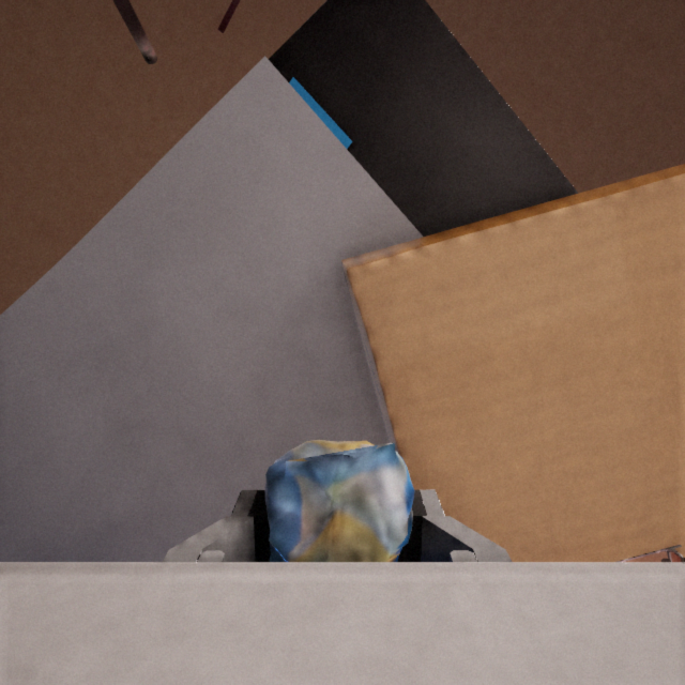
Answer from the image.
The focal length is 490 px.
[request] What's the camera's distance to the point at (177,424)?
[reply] 315 mm
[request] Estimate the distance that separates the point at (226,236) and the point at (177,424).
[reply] 124 mm
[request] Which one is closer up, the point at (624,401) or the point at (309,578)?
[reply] the point at (309,578)
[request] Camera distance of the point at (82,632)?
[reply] 83 mm
